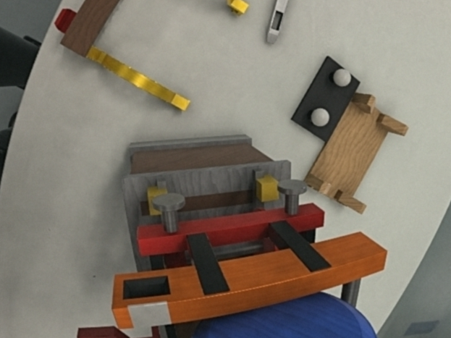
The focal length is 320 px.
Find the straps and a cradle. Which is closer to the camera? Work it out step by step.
Straps: pixel (75, 35), depth ≈ 20.5 cm
Cradle: pixel (358, 113), depth ≈ 35.3 cm
Depths: 20.5 < 35.3
Closer: straps
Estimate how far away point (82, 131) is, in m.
0.26
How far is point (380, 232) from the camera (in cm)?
41.5
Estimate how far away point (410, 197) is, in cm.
42.3
